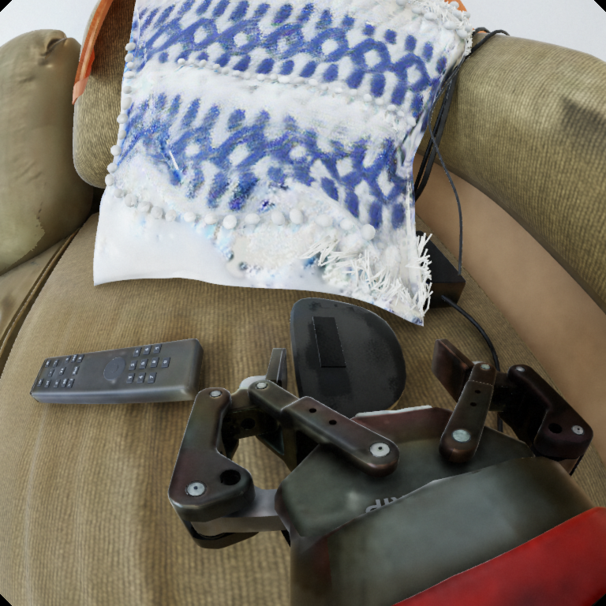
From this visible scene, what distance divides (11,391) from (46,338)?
0.260 feet

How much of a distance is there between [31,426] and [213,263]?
0.232 meters

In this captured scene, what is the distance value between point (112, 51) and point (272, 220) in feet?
1.239

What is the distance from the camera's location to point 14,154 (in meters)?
0.236

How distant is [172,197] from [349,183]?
0.145 meters

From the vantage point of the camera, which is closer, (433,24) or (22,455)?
(22,455)

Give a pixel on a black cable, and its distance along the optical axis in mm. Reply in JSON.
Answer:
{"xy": [446, 106], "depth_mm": 223}

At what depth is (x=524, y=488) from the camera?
0.031 meters

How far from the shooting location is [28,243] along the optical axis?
32.3 cm

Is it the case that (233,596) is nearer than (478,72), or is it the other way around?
(233,596)

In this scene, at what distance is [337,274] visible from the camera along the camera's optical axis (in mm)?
212

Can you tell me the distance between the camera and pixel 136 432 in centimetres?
16.5

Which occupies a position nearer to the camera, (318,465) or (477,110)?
(318,465)

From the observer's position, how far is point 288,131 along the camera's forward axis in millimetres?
202

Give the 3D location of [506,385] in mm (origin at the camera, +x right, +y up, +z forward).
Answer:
(93, -38, 106)

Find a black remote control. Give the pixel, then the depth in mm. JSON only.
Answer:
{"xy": [104, 385], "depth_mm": 171}

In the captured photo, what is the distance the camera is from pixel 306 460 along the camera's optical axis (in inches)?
3.05

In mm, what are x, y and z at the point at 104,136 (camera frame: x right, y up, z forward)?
(-273, 230, 286)

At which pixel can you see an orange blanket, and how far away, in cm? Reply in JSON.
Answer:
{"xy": [83, 69], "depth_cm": 19.6}

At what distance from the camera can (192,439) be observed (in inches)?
3.18
